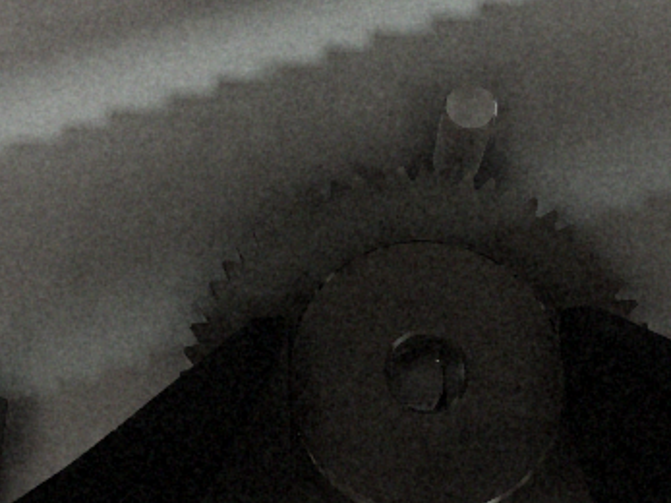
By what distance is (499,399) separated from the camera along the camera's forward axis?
105 millimetres

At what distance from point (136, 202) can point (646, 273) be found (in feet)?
0.266

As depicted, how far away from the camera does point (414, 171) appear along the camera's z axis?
14.4 centimetres

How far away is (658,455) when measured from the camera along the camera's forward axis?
8.2 cm

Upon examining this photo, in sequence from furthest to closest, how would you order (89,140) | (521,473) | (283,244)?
(89,140)
(283,244)
(521,473)

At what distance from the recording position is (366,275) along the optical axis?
11.0 cm

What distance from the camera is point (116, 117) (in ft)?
0.486

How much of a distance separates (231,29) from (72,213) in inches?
1.64

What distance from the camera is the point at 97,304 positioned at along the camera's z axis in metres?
0.138

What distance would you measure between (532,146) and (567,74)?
0.048 feet

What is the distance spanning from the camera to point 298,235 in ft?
0.404

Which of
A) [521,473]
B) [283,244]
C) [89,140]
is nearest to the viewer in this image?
[521,473]

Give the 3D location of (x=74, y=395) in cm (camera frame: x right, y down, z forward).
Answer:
(-3.9, 2.2, 13.3)

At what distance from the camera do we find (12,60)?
152 millimetres

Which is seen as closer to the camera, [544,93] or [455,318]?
[455,318]

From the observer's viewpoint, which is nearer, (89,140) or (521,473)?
(521,473)

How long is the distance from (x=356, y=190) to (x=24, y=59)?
6.7 centimetres

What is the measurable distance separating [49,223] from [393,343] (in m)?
0.065

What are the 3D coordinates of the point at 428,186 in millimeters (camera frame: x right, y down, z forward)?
(13, -9, 125)

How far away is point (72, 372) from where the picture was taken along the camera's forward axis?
13.4cm

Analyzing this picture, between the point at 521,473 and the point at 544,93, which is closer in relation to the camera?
the point at 521,473

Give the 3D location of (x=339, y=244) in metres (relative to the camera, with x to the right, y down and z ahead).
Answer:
(0.001, -0.001, 0.123)
